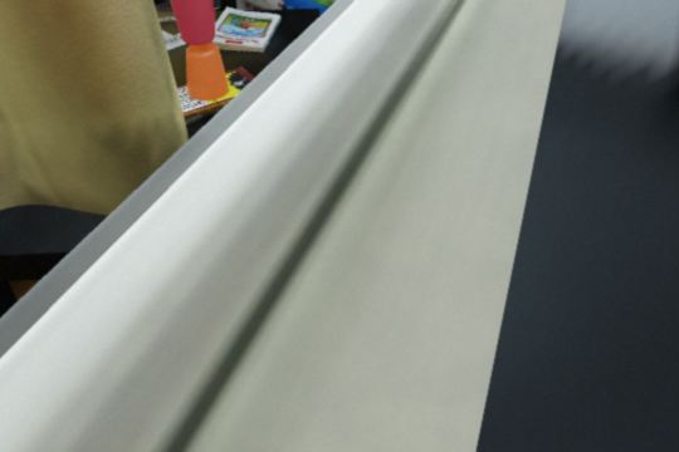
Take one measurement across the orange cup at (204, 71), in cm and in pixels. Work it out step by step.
True span ≈ 6.7 cm
Endpoints: (186, 73), (224, 70)
Apparent span = √((224 - 186)² + (73 - 70)²) = 38 px
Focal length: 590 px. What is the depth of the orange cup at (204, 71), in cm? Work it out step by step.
Distance from the camera = focal length × true span / apparent span = 590 × 6.7 / 38 = 104.0 cm
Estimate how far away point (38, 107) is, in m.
0.375
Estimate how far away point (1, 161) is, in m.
0.413
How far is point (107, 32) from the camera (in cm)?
33.4
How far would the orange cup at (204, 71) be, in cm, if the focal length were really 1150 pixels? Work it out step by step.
Distance from the camera = focal length × true span / apparent span = 1150 × 6.7 / 38 = 202.8 cm
